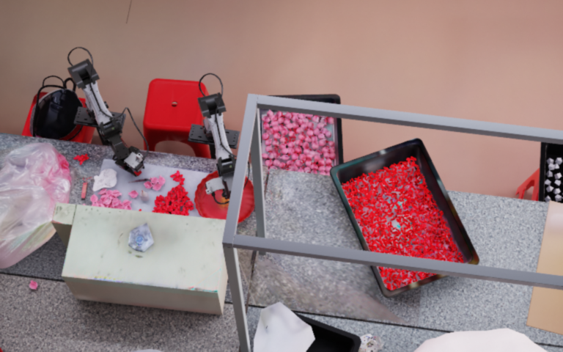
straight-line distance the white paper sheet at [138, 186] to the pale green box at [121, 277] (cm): 57
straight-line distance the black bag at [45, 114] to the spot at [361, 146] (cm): 156
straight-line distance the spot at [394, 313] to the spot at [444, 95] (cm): 160
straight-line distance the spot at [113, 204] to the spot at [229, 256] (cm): 142
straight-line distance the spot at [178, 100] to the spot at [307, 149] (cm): 66
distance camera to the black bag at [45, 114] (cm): 449
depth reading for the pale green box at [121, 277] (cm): 370
